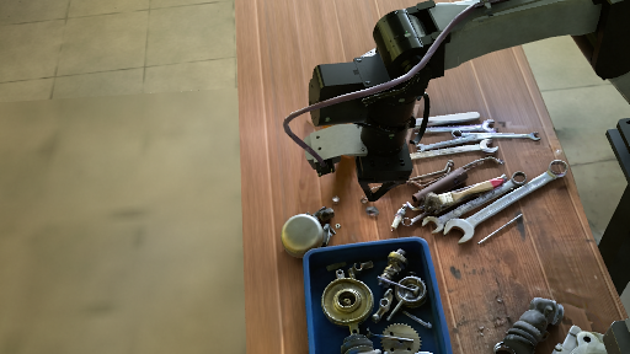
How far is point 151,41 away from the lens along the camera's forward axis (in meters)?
2.397

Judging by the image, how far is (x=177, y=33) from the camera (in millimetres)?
2413

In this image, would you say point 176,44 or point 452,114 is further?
point 176,44

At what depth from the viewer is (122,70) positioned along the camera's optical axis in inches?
91.16

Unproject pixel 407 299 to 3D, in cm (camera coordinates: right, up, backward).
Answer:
(13.5, -17.8, -101.6)

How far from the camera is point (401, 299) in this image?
1.009m

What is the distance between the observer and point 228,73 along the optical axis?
89.66 inches

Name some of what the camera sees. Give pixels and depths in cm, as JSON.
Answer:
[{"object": "intake elbow", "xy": [519, 336], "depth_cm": 94.8}, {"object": "combination spanner", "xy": [434, 153], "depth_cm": 118.8}, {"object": "double open spanner", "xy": [476, 128], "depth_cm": 121.7}, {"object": "toothed gear", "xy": [399, 330], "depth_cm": 99.2}, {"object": "large silver combination wrench", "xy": [484, 214], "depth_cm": 110.0}]

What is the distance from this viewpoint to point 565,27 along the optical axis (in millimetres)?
781

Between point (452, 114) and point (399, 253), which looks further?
point (452, 114)

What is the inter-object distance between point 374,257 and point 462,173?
0.682 ft

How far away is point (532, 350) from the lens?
0.938 meters

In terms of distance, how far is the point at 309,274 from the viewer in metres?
1.026

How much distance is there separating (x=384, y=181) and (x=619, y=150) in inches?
19.38

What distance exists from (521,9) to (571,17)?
0.060 meters

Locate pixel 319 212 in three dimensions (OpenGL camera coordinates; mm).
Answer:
(7, -56, -1120)

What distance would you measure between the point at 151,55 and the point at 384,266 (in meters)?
1.545

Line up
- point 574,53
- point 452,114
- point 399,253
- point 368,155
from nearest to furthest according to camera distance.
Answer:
point 368,155 → point 399,253 → point 452,114 → point 574,53
